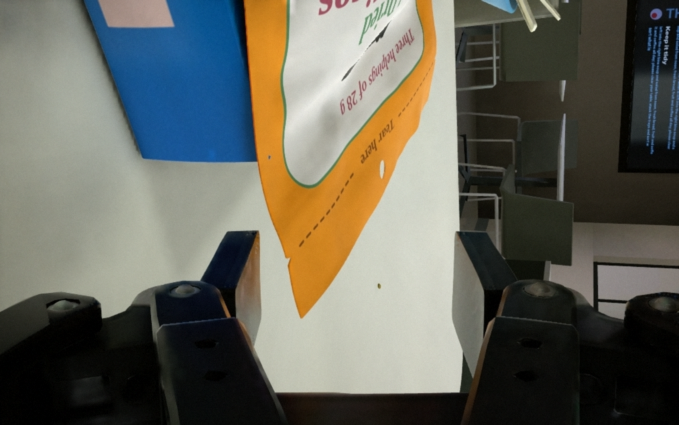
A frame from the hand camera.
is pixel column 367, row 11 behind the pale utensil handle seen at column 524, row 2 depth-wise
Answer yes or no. No
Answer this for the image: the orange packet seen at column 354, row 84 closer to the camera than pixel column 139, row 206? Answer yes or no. No
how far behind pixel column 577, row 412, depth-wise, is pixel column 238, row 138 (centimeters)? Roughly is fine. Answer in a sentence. It's 11 cm farther away.
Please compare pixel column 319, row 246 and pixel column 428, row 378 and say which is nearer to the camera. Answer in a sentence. I'd say pixel column 319, row 246.
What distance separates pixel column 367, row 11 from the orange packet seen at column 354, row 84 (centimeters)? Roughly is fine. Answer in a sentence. It's about 4 cm.
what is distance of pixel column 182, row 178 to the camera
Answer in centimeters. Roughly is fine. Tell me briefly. Close to 23 cm.
